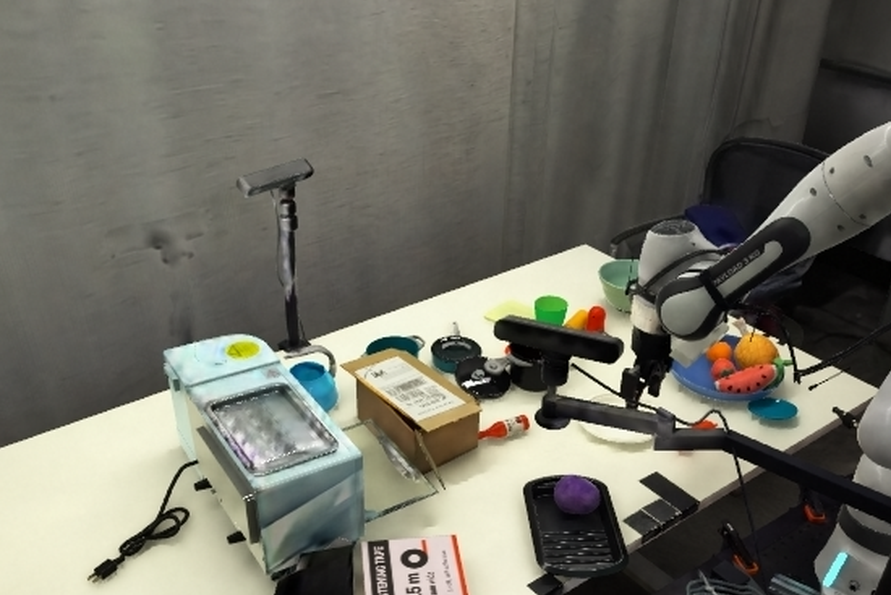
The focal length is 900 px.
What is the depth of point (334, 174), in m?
2.20
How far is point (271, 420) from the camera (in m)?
1.48
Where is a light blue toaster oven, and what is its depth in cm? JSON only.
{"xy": [375, 482], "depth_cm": 158.9}
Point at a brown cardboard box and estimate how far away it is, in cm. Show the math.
Pixel: (409, 385)
Endpoints: (351, 361), (469, 452)
Span in pixels = sqrt((469 - 351)^2 + (452 - 361)^2) = 149 px
Real span ≈ 29.5 cm
Depth = focal length * real span / span in pixels = 900 * 29.5 / 149 = 178.2 cm
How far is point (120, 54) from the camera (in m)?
1.76
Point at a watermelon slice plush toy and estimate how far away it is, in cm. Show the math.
Pixel: (755, 380)
Endpoints: (717, 391), (777, 371)
Span in pixels = sqrt((777 - 717)^2 + (391 - 371)^2) = 63 px
Real span ≈ 12.6 cm
Depth = focal length * real span / span in pixels = 900 * 12.6 / 63 = 180.0 cm
